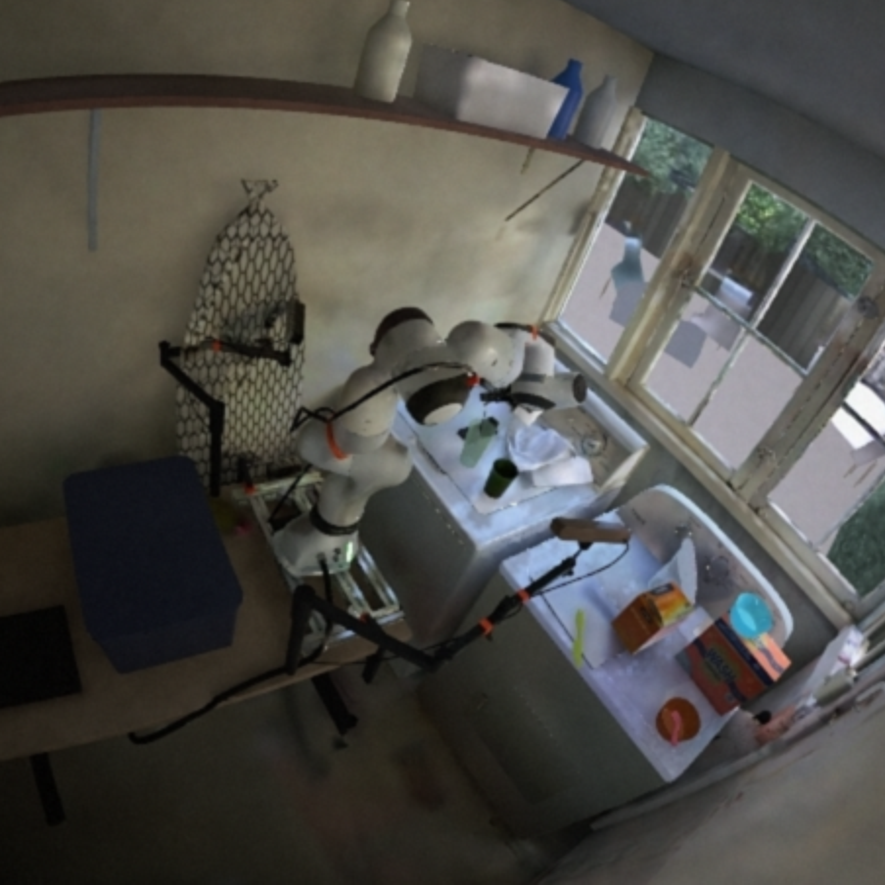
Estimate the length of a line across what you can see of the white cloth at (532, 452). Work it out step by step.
True size ~ 22.2 cm
Edges: (505, 452), (575, 452)
Size in the image = 575 - 505 = 70 px
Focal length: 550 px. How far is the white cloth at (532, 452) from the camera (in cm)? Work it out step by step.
Distance = focal length * true size / size in the image = 550 * 22.2 / 70 = 174.4 cm
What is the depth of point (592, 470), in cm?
176.1
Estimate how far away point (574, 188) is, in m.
1.796
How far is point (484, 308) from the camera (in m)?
1.973
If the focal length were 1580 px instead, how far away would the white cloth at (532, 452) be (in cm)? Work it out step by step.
Distance = focal length * true size / size in the image = 1580 * 22.2 / 70 = 501.1 cm
